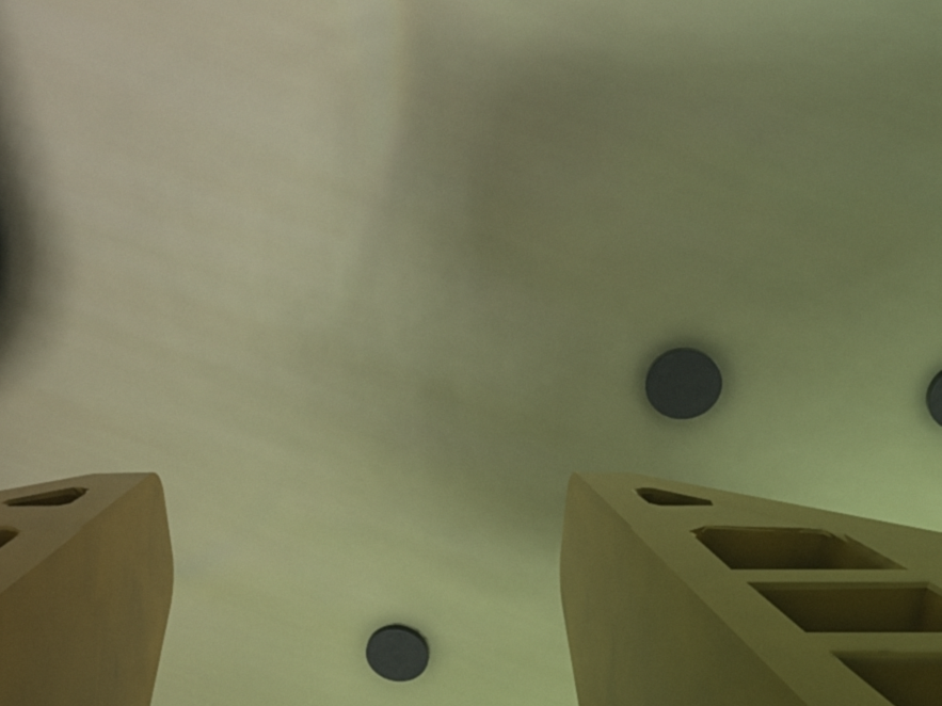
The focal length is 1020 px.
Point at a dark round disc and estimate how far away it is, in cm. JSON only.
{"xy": [674, 389], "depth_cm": 26.1}
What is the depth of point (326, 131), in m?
0.25
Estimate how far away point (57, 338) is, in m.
0.28
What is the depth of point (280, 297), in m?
0.27
